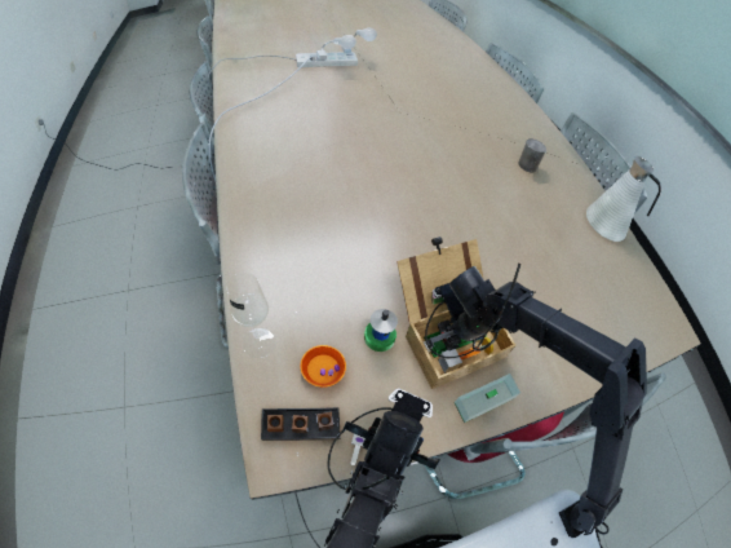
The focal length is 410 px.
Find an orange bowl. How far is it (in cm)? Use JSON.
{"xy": [317, 356], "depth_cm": 87.8}
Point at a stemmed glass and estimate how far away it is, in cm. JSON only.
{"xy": [252, 312], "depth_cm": 72.7}
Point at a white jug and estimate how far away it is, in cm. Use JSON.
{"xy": [612, 206], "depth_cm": 106.9}
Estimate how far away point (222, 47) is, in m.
1.798
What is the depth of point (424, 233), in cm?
109.7
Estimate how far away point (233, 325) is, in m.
0.917
